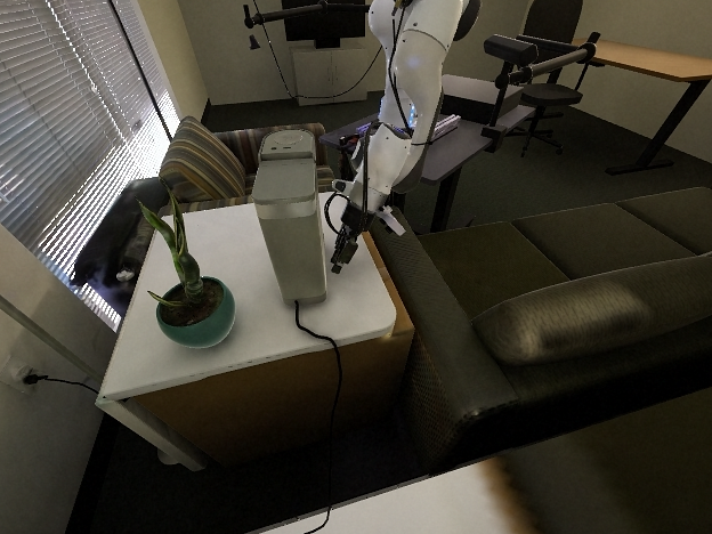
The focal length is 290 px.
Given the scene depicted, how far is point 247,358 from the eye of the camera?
0.601 metres

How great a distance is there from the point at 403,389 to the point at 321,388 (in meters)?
0.365

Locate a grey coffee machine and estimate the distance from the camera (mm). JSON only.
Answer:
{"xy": [294, 248], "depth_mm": 566}

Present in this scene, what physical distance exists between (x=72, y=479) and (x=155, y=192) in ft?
3.825

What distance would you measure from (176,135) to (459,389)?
1445mm

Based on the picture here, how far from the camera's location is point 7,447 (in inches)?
28.97

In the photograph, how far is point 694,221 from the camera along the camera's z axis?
1.299 metres

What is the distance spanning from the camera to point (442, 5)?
58.8cm

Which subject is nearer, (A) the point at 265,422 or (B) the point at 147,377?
(B) the point at 147,377

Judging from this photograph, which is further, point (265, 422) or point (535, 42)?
point (535, 42)

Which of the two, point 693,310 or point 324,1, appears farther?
point 324,1

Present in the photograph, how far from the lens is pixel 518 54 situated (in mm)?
562

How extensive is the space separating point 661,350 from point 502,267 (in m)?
0.489

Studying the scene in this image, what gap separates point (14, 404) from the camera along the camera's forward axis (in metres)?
0.770

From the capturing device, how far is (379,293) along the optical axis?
0.721 m

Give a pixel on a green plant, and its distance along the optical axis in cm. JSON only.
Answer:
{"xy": [199, 308], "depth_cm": 58.1}

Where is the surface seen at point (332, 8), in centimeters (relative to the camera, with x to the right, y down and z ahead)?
(-10.2, -111.1, 125.5)

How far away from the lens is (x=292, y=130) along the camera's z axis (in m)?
0.665

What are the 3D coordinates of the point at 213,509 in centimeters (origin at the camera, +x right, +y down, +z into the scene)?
(-46.5, 79.3, 96.0)
